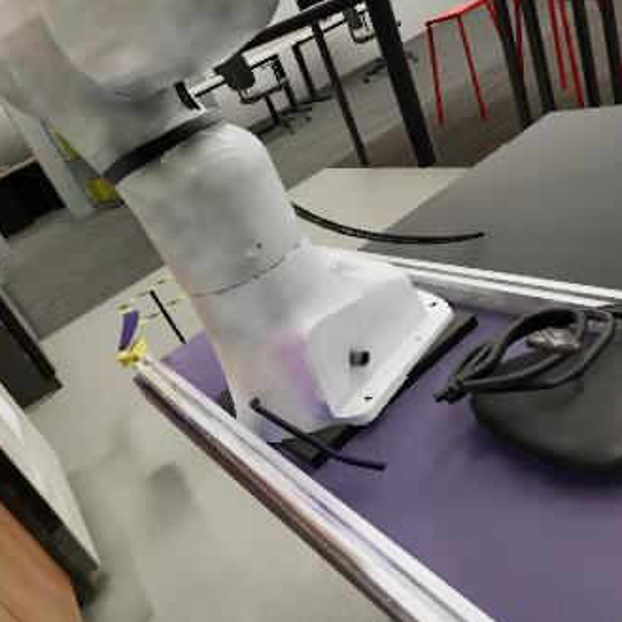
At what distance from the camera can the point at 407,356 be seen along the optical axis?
51.3 centimetres

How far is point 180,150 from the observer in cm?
42.0

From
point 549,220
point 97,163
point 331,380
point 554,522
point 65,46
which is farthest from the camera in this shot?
point 549,220

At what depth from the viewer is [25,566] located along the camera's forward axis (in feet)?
4.043

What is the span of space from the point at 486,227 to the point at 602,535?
20.59 inches

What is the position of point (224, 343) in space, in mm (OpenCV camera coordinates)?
(-69, 26, 475)

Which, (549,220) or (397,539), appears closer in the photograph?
(397,539)

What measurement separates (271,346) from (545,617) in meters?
0.256

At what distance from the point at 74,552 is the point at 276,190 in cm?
141.3

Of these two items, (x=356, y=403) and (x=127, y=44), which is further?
(x=356, y=403)

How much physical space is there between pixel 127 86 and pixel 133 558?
156.6cm

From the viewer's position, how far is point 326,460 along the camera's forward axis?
466 mm

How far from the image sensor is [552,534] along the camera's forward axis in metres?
0.338

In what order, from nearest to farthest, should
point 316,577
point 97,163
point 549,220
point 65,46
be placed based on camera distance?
point 65,46, point 97,163, point 549,220, point 316,577

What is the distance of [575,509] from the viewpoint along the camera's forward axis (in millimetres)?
345

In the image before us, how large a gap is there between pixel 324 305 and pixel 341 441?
10.9 cm

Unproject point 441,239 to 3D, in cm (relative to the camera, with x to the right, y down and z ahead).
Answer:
(15.5, -8.4, 70.8)

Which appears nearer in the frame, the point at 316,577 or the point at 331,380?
the point at 331,380

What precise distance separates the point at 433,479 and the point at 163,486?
1.641m

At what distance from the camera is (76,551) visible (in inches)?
59.82

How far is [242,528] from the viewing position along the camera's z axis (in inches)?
62.46

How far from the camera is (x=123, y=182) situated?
42.0cm

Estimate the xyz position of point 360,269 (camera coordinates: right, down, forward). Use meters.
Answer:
(0.042, -0.035, 0.509)
